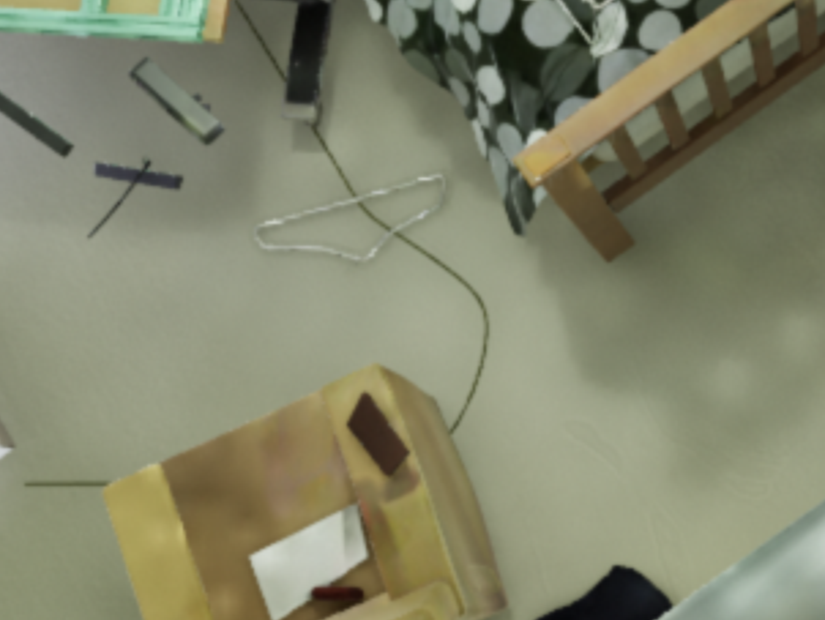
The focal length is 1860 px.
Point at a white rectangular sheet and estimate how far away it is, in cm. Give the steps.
Pixel: (323, 542)
Opposite edges: (262, 589), (363, 538)
Apparent size = √((363 − 262)² + (589 − 538)²) = 113 px
Actual size ≈ 21.8 cm
Distance = focal length × actual size ÷ apparent size = 1860 × 21.8 ÷ 113 = 358.8 cm
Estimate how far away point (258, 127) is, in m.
4.203
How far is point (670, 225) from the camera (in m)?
3.956
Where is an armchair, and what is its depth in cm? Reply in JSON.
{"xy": [280, 468], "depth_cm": 357.7}
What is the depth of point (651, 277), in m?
3.943
